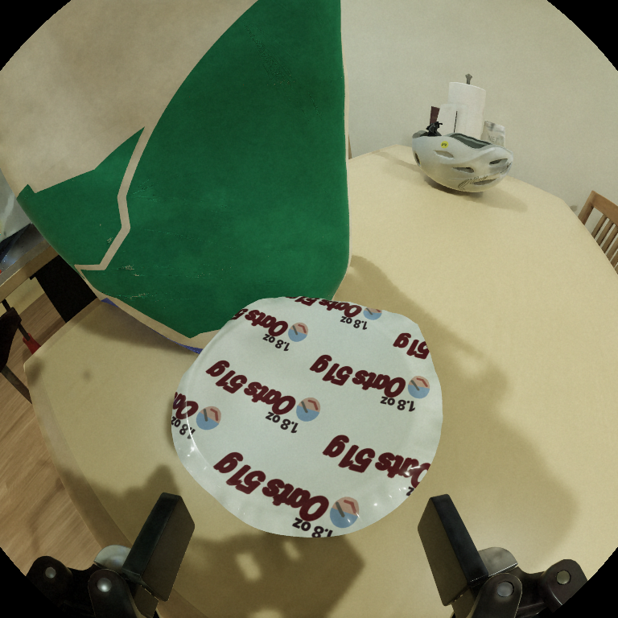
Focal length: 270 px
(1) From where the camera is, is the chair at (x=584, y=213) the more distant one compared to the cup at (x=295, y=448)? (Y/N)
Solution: Y
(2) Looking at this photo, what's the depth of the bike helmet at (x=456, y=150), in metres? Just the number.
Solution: 0.403
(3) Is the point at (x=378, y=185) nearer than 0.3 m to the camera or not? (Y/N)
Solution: N
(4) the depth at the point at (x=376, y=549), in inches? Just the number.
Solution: 4.0
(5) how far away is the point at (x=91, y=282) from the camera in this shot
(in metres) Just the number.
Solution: 0.118
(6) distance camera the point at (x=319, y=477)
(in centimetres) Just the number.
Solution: 6.8
